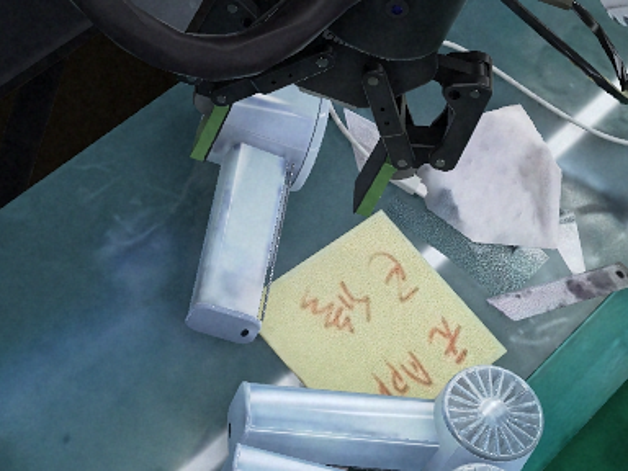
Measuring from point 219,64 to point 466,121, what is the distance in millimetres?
158

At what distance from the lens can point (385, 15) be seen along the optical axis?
0.942 m

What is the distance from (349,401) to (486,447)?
0.236ft

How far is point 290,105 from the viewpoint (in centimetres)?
111.4

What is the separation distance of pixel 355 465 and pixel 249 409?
7.1cm

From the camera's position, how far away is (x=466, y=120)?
1014mm

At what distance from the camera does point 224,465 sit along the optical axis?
1.031 meters

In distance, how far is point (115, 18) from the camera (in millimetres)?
894

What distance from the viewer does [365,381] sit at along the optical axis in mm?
1105

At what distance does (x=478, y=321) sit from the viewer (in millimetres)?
1156

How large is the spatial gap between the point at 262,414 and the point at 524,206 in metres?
0.245

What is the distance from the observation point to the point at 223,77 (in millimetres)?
916

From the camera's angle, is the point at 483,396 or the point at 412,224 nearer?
the point at 483,396

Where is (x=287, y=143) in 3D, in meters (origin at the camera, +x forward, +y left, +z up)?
(1.112, 0.014, 0.049)

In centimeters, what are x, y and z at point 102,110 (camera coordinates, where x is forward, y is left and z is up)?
(165.1, 16.8, 9.9)

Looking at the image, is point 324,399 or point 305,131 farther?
point 305,131

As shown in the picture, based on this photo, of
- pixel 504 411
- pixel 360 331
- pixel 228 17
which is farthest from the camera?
pixel 360 331
